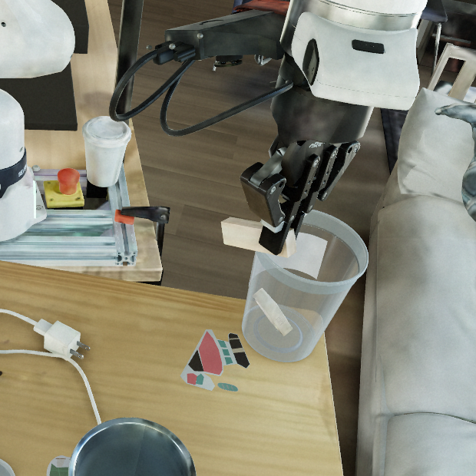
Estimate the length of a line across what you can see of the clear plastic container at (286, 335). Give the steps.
Physical span ≈ 16.7 cm
Opposite edges: (252, 348), (338, 218)
Span in the image = sqrt((338 - 252)^2 + (348 - 218)^2) = 156 px
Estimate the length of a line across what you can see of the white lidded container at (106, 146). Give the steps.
Physical span ≈ 7.6 cm
Opposite edges: (85, 145), (123, 157)
Span in the image = sqrt((123 - 85)^2 + (157 - 145)^2) = 40 px
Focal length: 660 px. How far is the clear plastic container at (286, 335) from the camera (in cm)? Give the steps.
Distance from the camera = focal length * physical span / span in the image = 660 * 16.7 / 156 = 70.7 cm
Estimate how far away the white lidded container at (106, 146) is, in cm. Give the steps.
Distance from the camera = focal length * physical span / span in the image = 660 * 7.6 / 40 = 125.4 cm
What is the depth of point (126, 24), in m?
1.177
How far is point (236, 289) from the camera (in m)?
2.143
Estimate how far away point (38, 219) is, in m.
1.171
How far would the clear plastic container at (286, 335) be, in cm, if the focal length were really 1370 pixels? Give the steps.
Distance from the camera = focal length * physical span / span in the image = 1370 * 16.7 / 156 = 146.7 cm
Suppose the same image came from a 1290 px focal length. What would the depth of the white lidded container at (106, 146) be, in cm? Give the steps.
Distance from the camera = focal length * physical span / span in the image = 1290 * 7.6 / 40 = 245.1 cm
